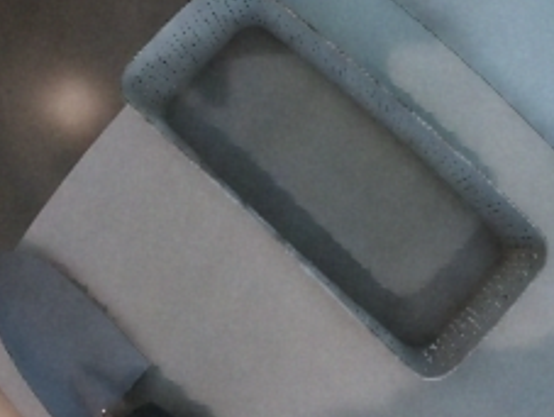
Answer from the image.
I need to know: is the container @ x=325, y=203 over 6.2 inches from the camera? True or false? true
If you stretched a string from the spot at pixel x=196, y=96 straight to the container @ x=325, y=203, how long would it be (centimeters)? That's roughly 11.2 centimeters.
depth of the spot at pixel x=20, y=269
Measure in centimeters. 32.0 centimeters from the camera.
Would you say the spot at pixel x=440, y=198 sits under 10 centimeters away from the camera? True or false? false
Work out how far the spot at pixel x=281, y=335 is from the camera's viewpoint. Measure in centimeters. Somewhere near 30.3 centimeters.
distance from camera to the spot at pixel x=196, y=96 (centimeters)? Looks like 32.5 centimeters.
